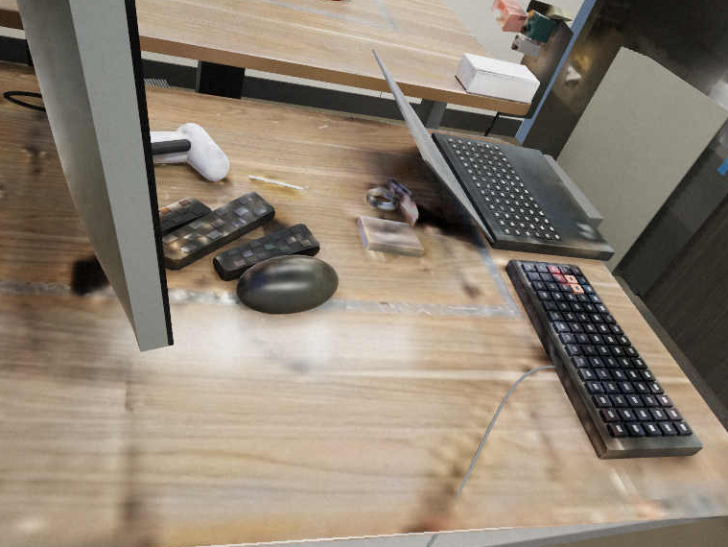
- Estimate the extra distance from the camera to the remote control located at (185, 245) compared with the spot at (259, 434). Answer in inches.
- In this image, the remote control located at (185, 245) is behind the spot at (259, 434) by roughly 5.0 in.
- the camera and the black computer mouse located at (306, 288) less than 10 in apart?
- No
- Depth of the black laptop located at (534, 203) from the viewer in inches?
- From the viewpoint of this photo, the black laptop located at (534, 203) is 36.7 in away.
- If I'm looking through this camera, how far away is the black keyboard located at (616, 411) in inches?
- The camera is separated from the black keyboard located at (616, 411) by 24.7 in.
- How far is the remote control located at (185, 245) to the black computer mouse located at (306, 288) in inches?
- The vector from the remote control located at (185, 245) to the black computer mouse located at (306, 288) has a length of 5.6 in.
